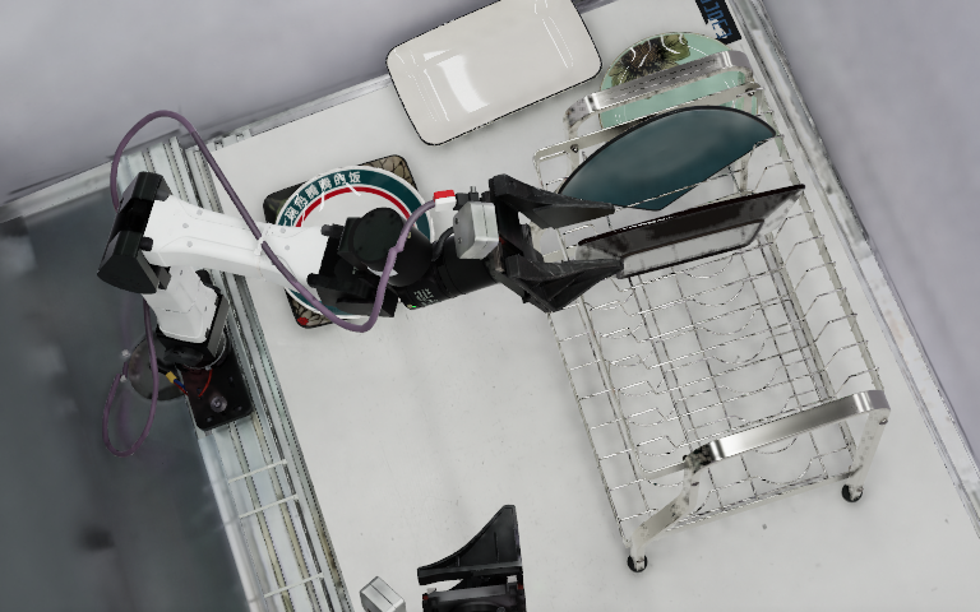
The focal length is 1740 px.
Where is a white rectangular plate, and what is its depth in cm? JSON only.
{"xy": [509, 60], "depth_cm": 225.6}
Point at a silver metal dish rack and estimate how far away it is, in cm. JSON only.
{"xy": [646, 534], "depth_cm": 187.7}
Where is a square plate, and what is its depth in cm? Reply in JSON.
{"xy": [403, 170], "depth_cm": 219.9}
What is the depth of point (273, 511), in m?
2.096
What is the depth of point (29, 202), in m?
2.264
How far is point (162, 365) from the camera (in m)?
2.206
